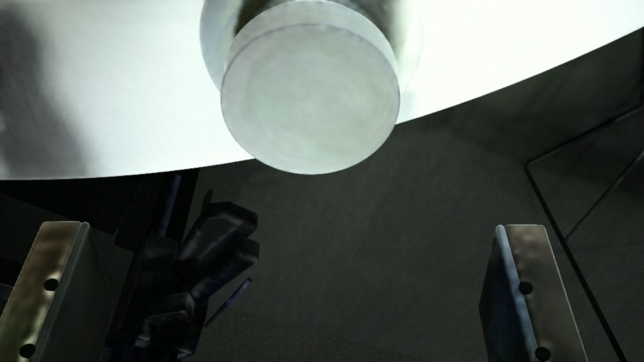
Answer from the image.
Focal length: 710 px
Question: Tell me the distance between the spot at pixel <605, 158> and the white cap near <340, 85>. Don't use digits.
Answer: one thousand six hundred five millimetres

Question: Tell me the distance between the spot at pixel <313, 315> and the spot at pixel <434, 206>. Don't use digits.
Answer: five hundred seventeen millimetres

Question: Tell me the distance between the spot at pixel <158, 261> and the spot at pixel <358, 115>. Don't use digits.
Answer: three hundred sixty-two millimetres

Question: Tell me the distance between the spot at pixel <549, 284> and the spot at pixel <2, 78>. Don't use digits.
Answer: two hundred thirty millimetres

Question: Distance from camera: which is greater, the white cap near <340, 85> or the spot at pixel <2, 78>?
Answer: the spot at pixel <2, 78>

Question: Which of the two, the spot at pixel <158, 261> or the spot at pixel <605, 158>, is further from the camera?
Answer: the spot at pixel <605, 158>

